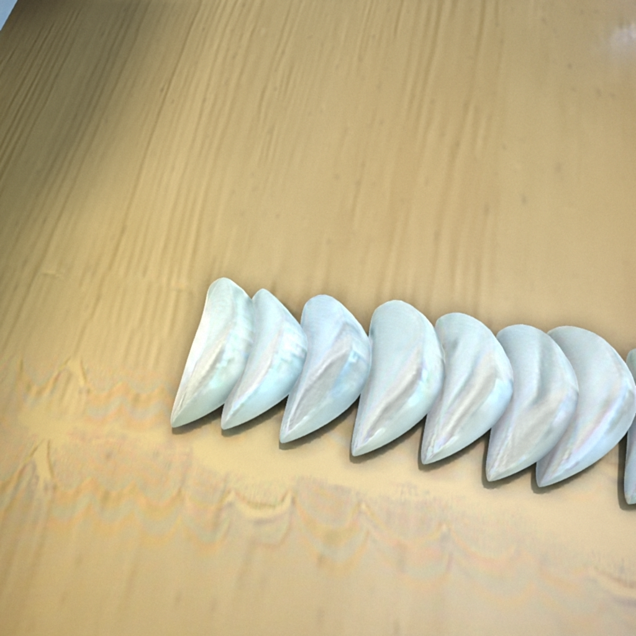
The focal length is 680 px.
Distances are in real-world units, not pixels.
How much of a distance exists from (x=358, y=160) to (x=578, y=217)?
77 mm

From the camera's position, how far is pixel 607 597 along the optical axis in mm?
169

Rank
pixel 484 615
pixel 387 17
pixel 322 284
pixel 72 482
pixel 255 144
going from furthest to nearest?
1. pixel 387 17
2. pixel 255 144
3. pixel 322 284
4. pixel 72 482
5. pixel 484 615

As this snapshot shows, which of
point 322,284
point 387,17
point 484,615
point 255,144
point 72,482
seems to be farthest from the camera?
point 387,17

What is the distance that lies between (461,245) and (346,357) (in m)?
0.065

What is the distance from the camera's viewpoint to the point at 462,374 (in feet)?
0.600

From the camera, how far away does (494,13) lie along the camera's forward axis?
0.887ft

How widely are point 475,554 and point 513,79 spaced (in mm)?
172

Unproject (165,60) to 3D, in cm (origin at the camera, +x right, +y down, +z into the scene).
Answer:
(-6.2, -10.5, 27.6)

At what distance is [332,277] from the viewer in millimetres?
220

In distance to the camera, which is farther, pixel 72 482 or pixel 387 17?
pixel 387 17

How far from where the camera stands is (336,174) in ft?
0.787

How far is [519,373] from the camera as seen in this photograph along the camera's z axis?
7.23 inches

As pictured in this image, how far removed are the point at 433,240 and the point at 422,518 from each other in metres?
0.090

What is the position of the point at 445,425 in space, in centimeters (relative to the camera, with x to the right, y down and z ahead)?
(3.4, 2.9, 17.9)

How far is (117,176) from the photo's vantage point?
0.249m

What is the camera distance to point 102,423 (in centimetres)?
20.4

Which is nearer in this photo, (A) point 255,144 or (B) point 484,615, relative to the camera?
(B) point 484,615

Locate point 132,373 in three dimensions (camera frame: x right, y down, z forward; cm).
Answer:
(-5.8, 1.7, 21.1)

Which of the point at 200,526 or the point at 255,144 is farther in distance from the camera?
the point at 255,144

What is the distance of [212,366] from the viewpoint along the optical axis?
0.187 meters

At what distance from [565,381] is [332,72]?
0.155m
